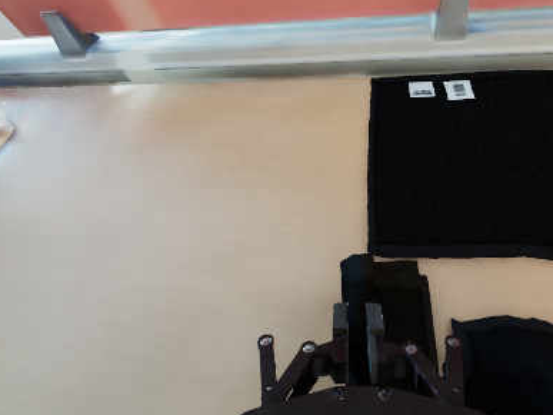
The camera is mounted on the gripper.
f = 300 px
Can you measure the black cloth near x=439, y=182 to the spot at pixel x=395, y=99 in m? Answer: approximately 0.163 metres
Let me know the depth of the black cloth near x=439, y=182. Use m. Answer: approximately 0.326 metres
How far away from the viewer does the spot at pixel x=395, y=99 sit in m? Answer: approximately 0.413 metres
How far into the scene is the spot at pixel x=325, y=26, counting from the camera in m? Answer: approximately 0.475 metres
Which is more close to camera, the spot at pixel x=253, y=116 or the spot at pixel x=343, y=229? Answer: the spot at pixel x=343, y=229
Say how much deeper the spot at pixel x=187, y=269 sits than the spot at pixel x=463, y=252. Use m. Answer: approximately 0.089 metres
